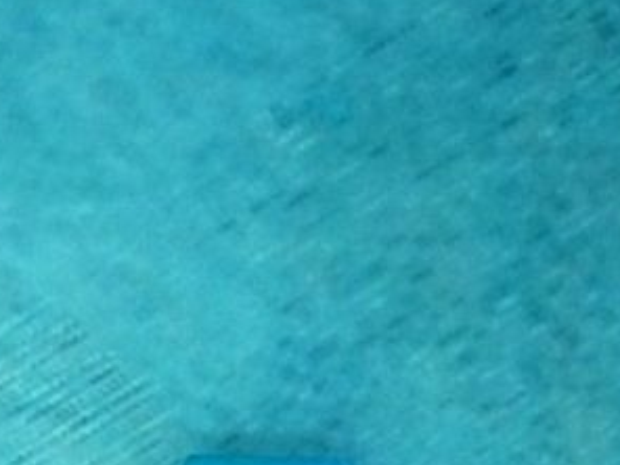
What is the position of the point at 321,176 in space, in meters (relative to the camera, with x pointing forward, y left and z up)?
(0.201, -0.002, 0.010)

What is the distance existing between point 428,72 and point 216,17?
0.041 metres

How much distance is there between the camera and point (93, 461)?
0.655 feet

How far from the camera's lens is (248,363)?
201 millimetres

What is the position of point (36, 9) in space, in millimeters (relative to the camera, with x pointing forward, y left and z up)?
(200, 52, 42)

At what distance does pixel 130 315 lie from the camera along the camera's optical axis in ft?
0.656

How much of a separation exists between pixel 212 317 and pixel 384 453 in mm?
40

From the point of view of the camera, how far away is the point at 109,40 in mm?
200

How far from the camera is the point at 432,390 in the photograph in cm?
20.1

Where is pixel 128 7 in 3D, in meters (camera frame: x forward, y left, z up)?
(0.201, 0.034, 0.043)

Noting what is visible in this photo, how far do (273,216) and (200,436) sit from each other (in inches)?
1.68

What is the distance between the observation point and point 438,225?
0.202m

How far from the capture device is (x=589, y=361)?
7.97 inches

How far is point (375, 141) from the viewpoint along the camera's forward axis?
0.662 feet

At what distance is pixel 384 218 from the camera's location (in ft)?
0.661
